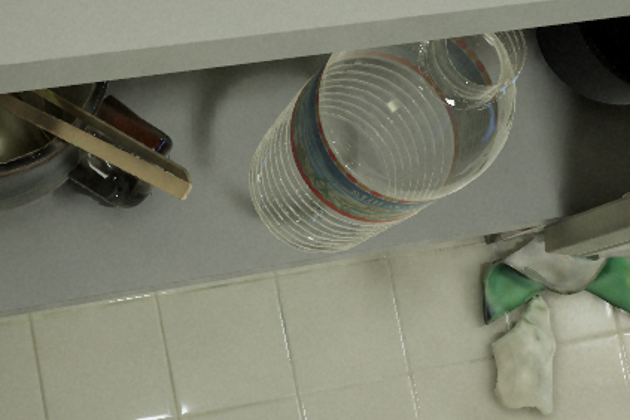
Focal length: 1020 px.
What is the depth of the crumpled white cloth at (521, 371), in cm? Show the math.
True span ≈ 9.8 cm
Edges: (520, 407), (525, 307)
Apparent span = √((525 − 520)² + (407 − 307)²) = 100 px
Distance = focal length × true span / apparent span = 1020 × 9.8 / 100 = 100.0 cm
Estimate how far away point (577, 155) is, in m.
0.496
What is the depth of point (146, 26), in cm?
21.3
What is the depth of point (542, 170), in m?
0.491
